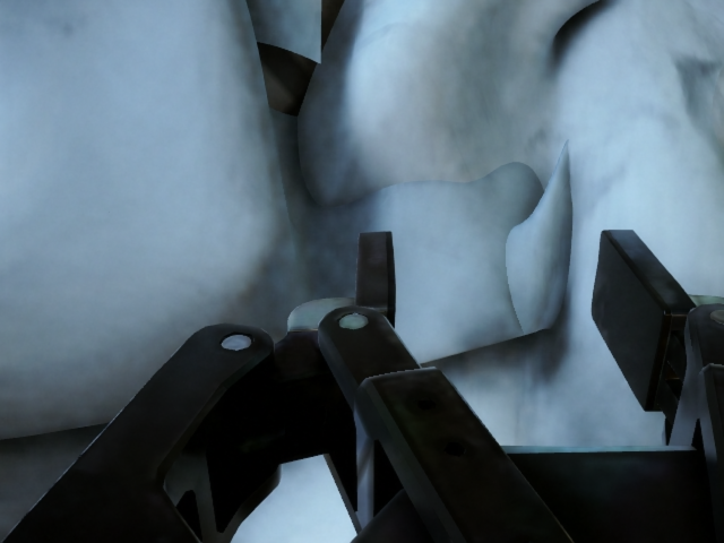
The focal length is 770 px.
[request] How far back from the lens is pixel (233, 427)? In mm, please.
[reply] It's about 121 mm away.
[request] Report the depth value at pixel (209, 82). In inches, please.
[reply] Maybe 6.8 in.
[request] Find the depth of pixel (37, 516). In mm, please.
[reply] Depth: 86 mm.
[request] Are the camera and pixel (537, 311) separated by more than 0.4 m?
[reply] no
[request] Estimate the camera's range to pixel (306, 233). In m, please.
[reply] It's about 0.209 m away.
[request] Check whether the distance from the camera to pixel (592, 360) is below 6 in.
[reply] no
